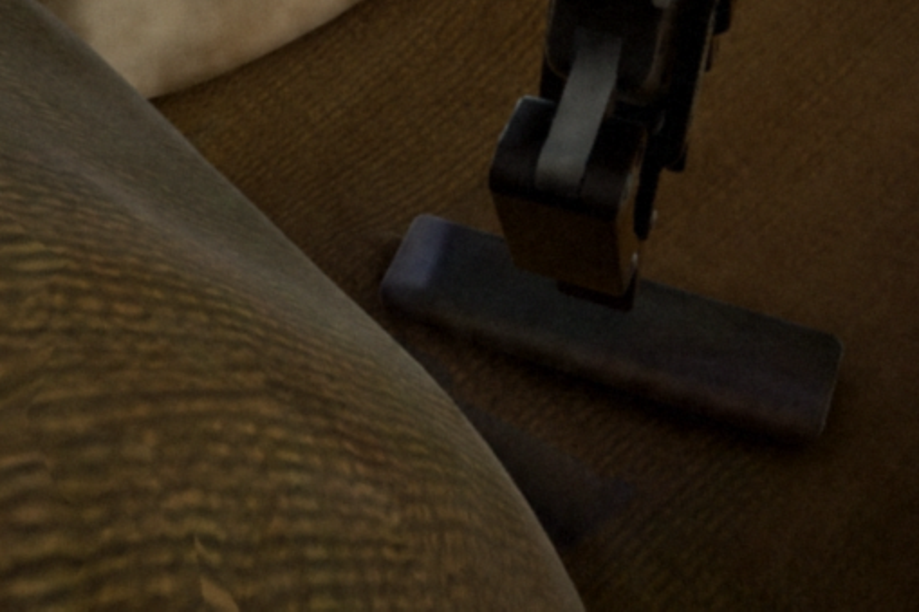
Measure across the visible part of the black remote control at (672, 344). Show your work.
True size ≈ 14.7 cm
Endpoints: (395, 256), (831, 395)
Size in the image = √((831 - 395)² + (395 - 256)²) = 458 px
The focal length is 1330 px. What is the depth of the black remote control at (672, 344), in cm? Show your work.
Distance = focal length · true size / size in the image = 1330 · 14.7 / 458 = 42.7 cm
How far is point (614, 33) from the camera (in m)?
0.26
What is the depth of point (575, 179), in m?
0.26
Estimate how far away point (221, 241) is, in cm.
25.5
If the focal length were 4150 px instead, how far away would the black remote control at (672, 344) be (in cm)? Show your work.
Distance = focal length · true size / size in the image = 4150 · 14.7 / 458 = 133.2 cm
